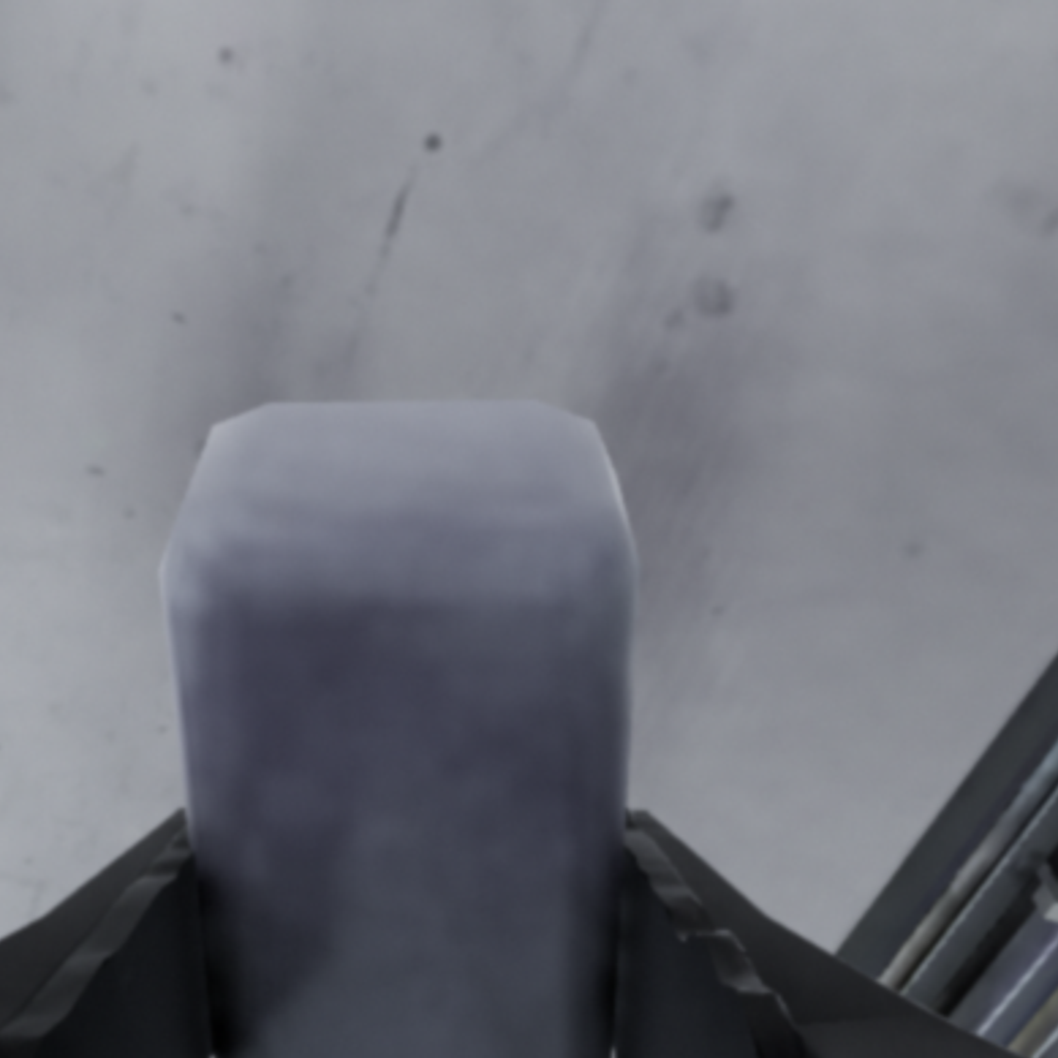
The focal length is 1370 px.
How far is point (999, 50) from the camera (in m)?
0.215
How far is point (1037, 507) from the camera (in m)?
0.259
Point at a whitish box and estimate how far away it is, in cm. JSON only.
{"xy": [352, 966], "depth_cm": 12.3}
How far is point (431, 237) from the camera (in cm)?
22.9
